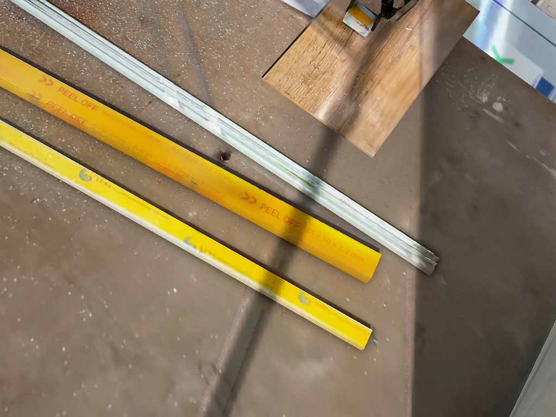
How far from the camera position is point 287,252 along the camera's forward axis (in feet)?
3.603

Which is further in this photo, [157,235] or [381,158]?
[381,158]

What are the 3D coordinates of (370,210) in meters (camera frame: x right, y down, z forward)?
(0.163, 0.004, 1.160)

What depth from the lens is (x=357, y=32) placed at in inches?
47.26

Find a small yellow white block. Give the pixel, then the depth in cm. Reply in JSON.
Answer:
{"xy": [358, 21], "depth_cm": 115.7}

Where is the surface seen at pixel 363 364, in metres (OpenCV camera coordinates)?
(0.137, 0.249, 1.051)

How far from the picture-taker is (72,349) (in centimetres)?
96.8

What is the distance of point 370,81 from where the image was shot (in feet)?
3.814

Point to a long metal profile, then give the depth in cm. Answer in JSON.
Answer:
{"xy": [396, 237], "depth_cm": 113.2}

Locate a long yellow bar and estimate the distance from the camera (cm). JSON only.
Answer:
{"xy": [324, 238], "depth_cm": 109.2}

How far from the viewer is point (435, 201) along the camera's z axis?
1.195 m

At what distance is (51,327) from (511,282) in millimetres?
775

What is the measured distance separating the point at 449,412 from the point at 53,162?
754 mm

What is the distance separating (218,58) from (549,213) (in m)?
0.685

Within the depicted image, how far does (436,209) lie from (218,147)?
0.408 m

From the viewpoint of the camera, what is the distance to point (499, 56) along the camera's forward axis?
2223mm

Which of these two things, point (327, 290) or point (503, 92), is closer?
point (327, 290)

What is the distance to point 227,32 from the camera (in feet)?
4.086

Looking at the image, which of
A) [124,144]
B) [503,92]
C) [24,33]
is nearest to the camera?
[124,144]

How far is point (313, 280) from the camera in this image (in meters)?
1.088
